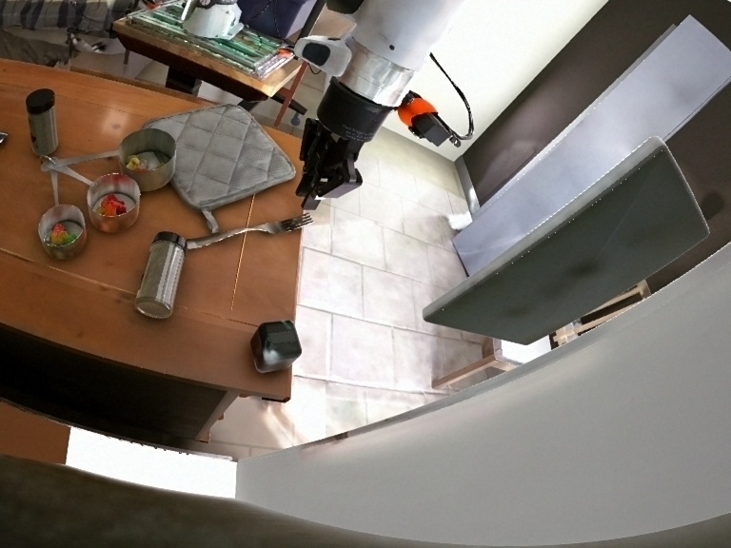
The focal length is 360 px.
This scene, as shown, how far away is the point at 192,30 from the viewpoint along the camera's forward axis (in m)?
0.760

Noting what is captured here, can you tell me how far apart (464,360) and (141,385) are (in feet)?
5.386

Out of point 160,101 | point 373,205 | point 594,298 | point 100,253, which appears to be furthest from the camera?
point 373,205

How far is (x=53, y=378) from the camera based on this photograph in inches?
17.58

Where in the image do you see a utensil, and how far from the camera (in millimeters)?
[270,226], 495 millimeters

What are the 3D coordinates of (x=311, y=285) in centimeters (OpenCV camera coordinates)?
(-23.7, 5.2, 156.6)

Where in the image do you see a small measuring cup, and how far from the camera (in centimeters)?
[75,217], 33.7 centimeters

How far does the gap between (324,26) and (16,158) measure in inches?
57.47

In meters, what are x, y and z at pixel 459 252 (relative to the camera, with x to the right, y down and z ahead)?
(0.600, -0.137, 2.236)

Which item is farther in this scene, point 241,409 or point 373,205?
point 373,205

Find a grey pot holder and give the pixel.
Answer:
[232, 146]

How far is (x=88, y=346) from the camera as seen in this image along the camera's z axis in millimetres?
292

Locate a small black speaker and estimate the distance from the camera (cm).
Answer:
[278,338], 36.0 cm

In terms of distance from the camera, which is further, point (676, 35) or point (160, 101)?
point (676, 35)

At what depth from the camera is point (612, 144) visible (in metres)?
1.366

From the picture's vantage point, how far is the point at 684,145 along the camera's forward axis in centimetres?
117.8

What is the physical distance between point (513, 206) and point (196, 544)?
2.030 m

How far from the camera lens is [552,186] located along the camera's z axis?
167.2 cm

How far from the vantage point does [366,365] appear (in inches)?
58.83

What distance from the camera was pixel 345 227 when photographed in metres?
1.864

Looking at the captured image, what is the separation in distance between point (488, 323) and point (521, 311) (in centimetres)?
1.6
